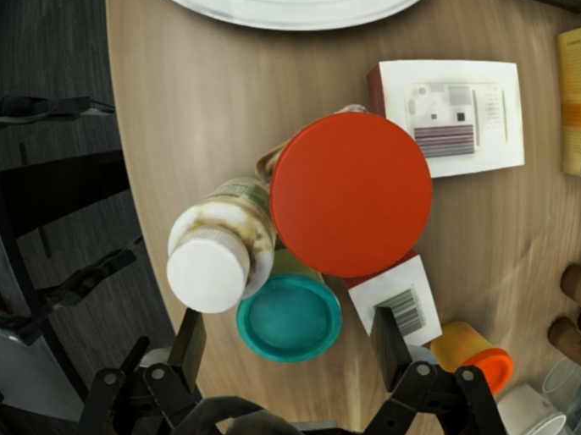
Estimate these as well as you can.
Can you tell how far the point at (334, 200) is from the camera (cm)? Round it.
about 8cm
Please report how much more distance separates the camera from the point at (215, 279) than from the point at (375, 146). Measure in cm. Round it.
about 2cm
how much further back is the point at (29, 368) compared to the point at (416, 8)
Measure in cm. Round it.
about 11cm
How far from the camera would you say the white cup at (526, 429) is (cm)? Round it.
about 19cm
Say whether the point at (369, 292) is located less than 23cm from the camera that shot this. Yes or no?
yes
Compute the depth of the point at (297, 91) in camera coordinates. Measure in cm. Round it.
about 17cm
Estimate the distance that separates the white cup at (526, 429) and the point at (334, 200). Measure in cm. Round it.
about 32cm
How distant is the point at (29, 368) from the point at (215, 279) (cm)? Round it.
about 40cm
